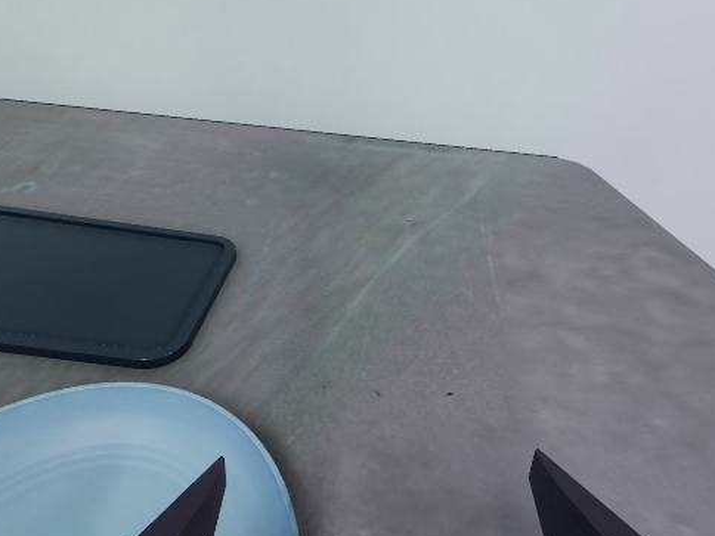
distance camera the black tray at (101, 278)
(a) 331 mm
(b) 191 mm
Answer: a
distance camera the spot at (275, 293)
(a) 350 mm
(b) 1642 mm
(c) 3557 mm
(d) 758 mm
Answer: a
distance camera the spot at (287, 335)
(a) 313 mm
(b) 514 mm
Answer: a
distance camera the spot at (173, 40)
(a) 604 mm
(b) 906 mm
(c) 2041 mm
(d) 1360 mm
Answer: a
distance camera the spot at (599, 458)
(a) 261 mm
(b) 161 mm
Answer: a
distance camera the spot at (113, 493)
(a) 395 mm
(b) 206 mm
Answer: b
